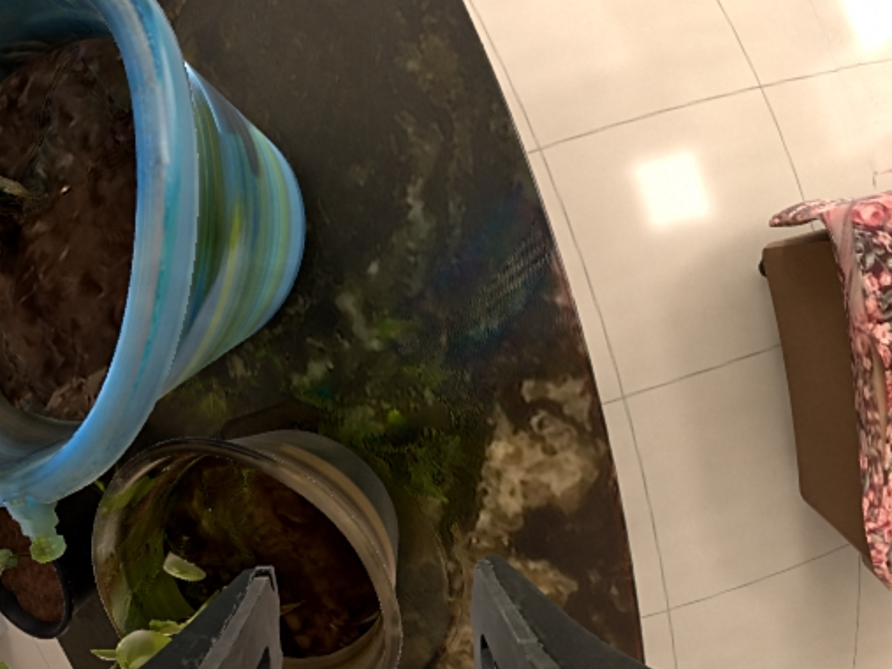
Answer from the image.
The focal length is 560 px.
[INFO] the surface at (178,245) forward offset from the fingertips along the gripper's pointing direction: 2.6 centimeters
[INFO] the flower pot at (20,580) L/R of the gripper: left
[INFO] Vertical direction from the gripper's centerline to the flower pot at (20,580) in wrist view: down
[INFO] depth at the flower pot at (20,580): 24.0 centimeters
[INFO] Image-frame vertical shift to point the jaws at the surface at (222,39): up
